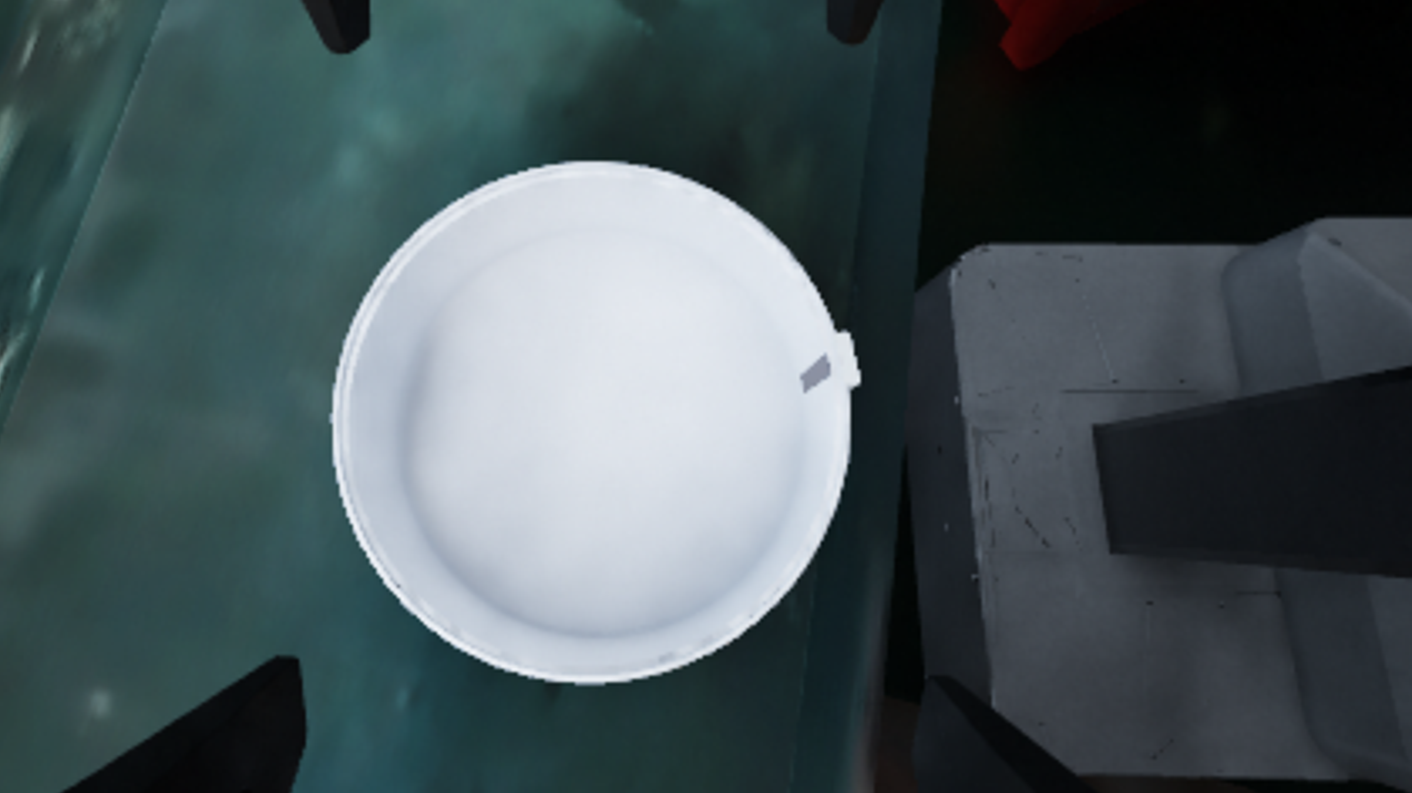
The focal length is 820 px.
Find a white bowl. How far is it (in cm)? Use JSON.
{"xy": [633, 431], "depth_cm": 34.2}
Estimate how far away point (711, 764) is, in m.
0.311
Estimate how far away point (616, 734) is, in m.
0.315
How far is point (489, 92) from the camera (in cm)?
39.0
